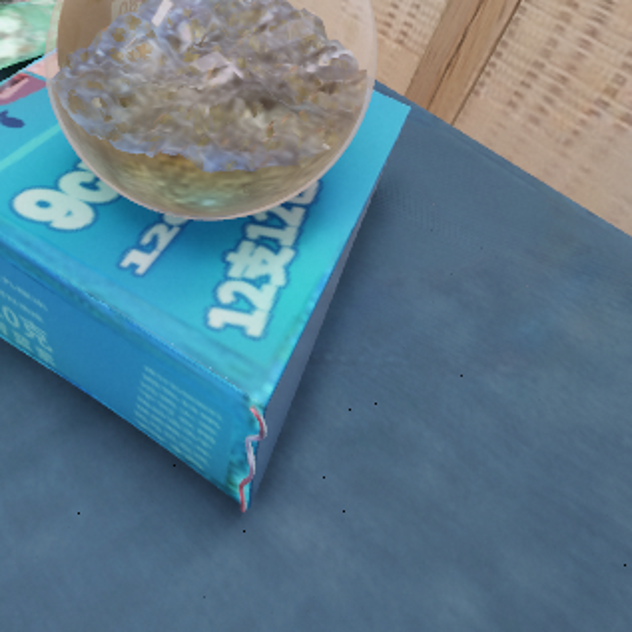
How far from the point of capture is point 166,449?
19.2 centimetres

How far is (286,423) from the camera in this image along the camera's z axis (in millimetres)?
209

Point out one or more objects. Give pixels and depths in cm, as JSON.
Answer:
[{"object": "clear jar", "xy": [166, 50], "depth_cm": 11.8}]

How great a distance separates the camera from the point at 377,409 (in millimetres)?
223

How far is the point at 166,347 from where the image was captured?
0.502ft

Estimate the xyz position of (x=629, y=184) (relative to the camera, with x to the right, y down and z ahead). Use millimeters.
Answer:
(259, -125, 567)

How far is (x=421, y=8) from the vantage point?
1.985ft

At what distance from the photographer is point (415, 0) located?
1.981 feet

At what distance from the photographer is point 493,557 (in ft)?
0.687

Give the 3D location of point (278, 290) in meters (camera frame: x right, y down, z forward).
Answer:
(-0.012, -0.009, 0.171)

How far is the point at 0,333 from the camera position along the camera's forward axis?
0.187 metres
